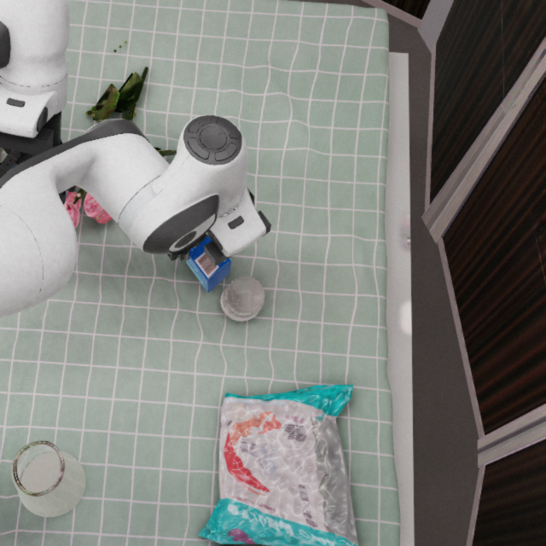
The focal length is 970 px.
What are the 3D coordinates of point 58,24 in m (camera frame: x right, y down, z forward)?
(-0.250, -0.289, 1.127)

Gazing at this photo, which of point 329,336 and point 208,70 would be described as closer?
point 329,336

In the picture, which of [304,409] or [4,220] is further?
[304,409]

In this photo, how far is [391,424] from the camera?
4.902ft

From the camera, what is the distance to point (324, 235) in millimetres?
1581

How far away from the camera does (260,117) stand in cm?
163.9

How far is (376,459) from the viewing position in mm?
1472

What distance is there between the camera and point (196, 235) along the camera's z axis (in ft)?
3.862

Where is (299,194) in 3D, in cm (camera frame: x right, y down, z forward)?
(4.4, -13.0, 160.0)

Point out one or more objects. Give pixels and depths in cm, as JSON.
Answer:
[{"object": "clear glass vase", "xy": [52, 472], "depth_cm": 142.1}, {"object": "small round jar", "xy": [241, 299], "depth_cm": 149.6}, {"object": "pink roses", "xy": [112, 103], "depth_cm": 159.3}]

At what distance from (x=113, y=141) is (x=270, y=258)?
47.3 cm

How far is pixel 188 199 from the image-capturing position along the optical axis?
1.131 m

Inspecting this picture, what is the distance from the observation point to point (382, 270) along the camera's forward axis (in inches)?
61.80

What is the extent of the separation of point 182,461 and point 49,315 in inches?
12.11

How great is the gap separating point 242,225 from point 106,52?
1.863ft

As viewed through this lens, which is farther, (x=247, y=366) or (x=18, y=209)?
(x=247, y=366)

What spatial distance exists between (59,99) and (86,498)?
589mm

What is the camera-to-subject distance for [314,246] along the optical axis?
1573 millimetres
